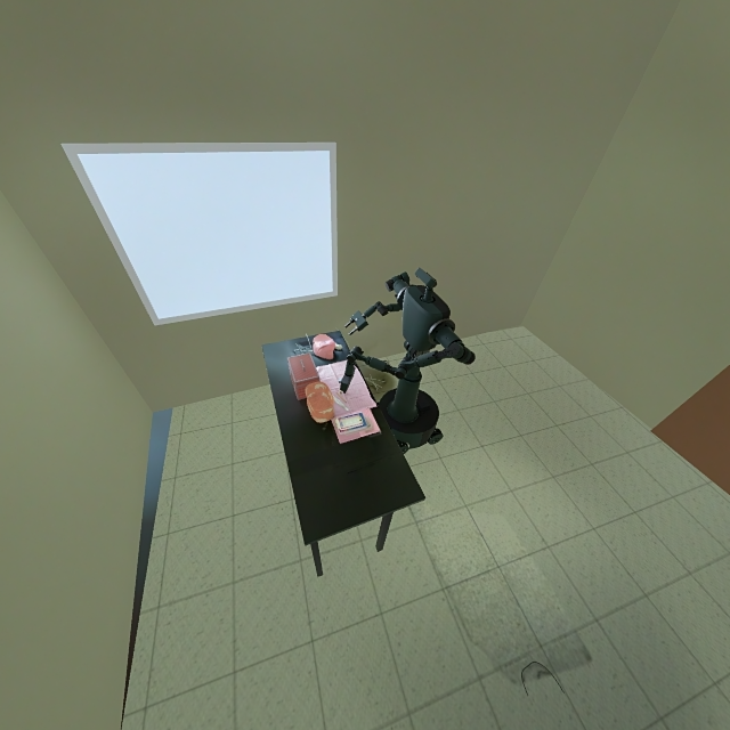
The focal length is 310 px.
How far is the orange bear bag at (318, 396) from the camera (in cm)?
189.9
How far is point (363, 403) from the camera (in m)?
1.907
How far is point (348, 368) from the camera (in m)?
1.782
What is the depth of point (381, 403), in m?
2.516
